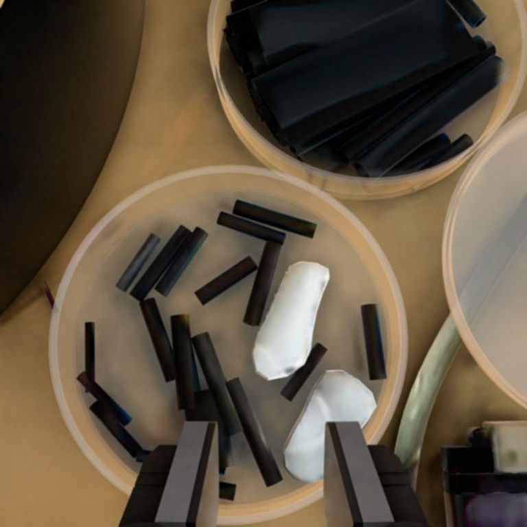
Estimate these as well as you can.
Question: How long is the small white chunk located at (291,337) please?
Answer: 33 mm

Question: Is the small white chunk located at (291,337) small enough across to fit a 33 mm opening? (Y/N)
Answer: Y

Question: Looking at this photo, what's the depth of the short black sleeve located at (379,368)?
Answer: 168 mm

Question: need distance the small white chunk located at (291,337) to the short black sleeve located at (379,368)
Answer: 25 mm

